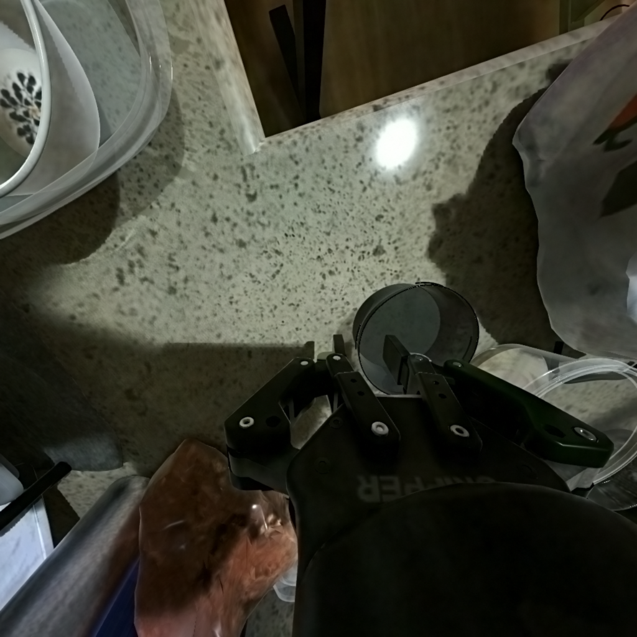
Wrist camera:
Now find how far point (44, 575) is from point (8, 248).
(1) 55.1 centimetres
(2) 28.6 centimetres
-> (2)
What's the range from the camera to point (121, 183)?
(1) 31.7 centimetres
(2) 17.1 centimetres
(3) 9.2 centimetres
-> (2)
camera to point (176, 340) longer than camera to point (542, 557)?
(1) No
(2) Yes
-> (2)
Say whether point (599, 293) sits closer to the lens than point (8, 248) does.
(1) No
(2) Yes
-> (2)
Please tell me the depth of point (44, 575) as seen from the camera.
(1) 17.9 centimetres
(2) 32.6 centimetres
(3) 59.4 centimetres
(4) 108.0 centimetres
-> (1)
